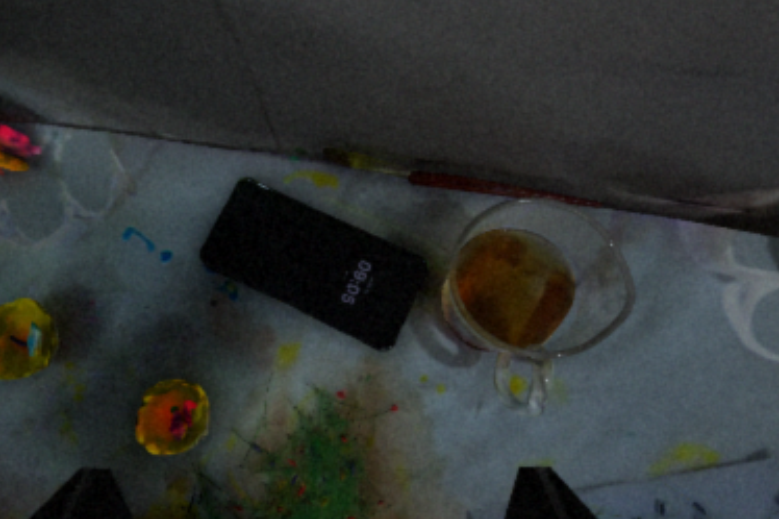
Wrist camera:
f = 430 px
Width-wise, the black phone comes in at 0.07 m.
The camera is separated from the yellow bowl at column 3, row 355 by 0.33 m.
Relative to the camera, the black phone sits at a depth of 0.32 m.
